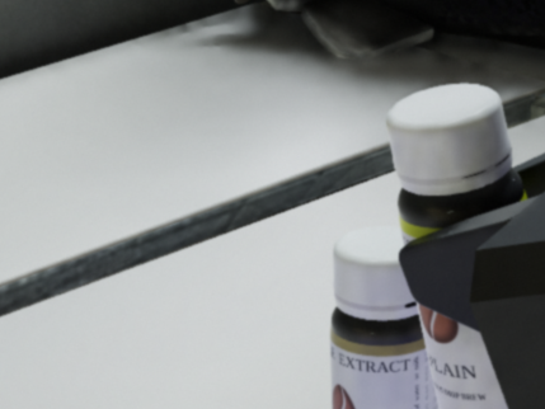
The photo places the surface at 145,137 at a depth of 0.888 m.
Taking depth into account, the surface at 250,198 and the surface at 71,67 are 0.148 m apart.
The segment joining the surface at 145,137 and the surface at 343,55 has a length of 0.105 m.
